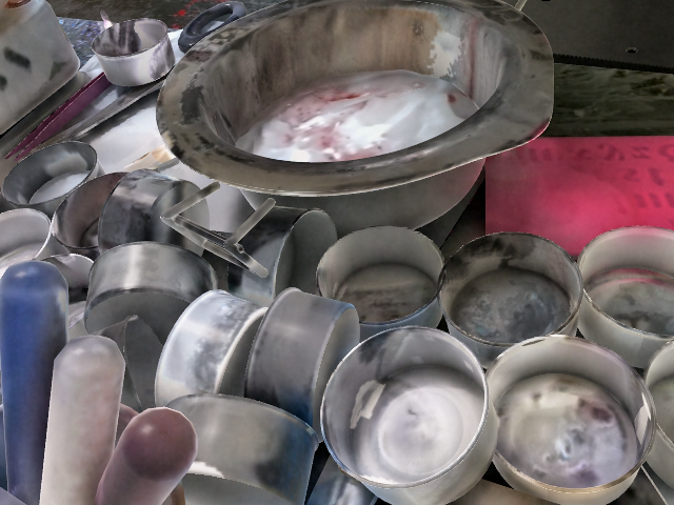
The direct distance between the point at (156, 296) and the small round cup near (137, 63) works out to 18 centimeters.
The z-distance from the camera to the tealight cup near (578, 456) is 16 centimeters.
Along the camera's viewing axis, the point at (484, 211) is 23 centimeters out.
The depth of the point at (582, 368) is 17 centimeters.
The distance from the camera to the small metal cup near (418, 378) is 16 centimeters.
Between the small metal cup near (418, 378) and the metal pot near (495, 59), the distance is 12 centimeters.
